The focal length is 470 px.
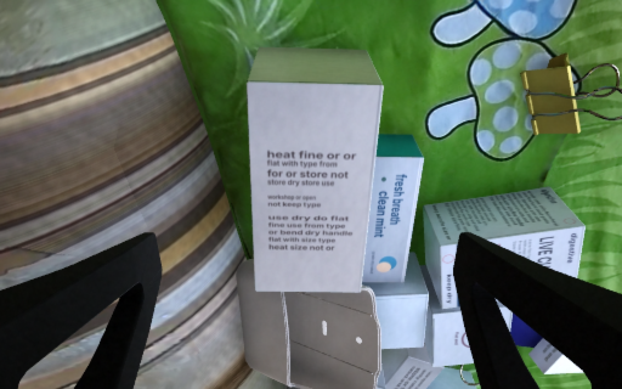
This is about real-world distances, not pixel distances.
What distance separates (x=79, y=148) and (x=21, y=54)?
0.118ft

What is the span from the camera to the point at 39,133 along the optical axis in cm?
16.6

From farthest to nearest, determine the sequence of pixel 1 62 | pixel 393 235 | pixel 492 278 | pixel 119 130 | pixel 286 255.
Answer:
pixel 393 235
pixel 286 255
pixel 119 130
pixel 1 62
pixel 492 278

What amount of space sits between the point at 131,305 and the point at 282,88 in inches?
3.44

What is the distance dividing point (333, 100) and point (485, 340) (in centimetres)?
9.4

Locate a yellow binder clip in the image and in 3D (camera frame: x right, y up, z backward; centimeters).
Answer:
[542, 85], at (10.4, 4.9, -21.1)

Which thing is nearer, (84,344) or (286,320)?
(84,344)

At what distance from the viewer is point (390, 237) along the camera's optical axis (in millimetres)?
228

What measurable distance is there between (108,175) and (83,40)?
0.05 meters

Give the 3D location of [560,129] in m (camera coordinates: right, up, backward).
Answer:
(0.116, 0.030, -0.219)

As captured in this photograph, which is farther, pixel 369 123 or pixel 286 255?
pixel 286 255

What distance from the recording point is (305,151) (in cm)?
17.8

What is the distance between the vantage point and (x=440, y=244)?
0.22 metres

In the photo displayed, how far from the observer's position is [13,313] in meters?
0.07

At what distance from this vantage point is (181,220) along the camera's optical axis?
21.4 cm

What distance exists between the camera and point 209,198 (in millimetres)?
231

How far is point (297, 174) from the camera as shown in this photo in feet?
0.60

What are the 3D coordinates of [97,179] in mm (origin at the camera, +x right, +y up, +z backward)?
(-81, 6, -180)

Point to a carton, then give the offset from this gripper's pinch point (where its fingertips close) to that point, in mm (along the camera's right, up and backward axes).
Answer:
(294,100), offset (-5, 49, -36)
